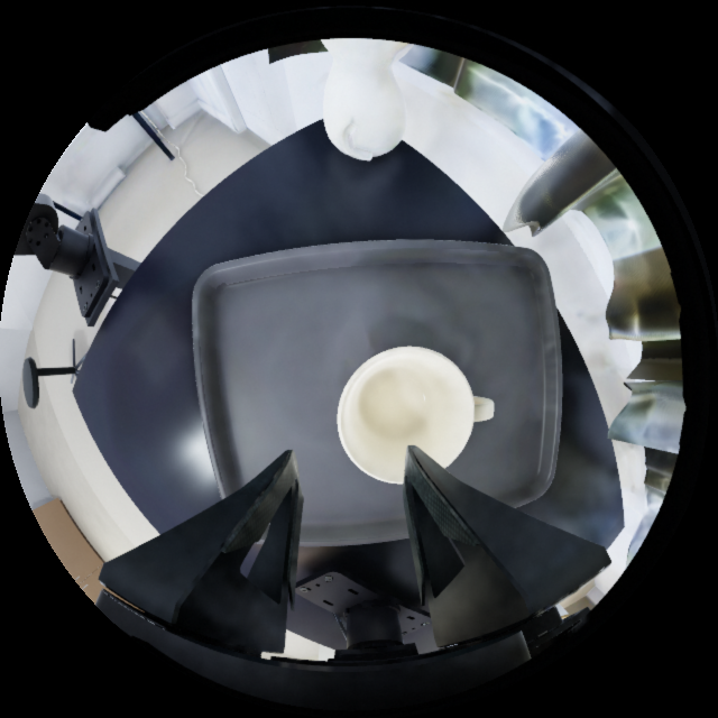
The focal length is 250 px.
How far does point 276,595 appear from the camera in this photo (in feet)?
0.170

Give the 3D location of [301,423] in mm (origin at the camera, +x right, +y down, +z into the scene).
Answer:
(-51, 57, 211)

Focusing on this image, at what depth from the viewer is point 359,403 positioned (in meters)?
0.200

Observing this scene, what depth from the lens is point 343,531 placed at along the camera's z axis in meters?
0.205

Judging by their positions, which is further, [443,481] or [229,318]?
[229,318]

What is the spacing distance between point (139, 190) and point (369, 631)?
6.929ft

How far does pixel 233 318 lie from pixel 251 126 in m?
1.454

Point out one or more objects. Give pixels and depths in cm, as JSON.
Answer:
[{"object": "white vase", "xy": [370, 109], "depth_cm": 14.1}, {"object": "cream cup", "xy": [423, 395], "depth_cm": 20.6}]

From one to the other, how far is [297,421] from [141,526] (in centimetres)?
182.2

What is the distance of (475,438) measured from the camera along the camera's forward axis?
0.710ft

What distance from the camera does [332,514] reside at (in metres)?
0.212

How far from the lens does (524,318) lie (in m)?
0.217

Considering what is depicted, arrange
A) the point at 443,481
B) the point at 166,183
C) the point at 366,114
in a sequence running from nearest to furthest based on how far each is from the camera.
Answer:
the point at 443,481 → the point at 366,114 → the point at 166,183

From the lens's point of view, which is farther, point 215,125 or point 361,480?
point 215,125

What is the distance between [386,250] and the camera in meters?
0.197

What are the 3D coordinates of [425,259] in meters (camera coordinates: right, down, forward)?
(0.061, -0.091, 0.209)

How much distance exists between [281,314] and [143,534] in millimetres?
1935

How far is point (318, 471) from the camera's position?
0.212 meters
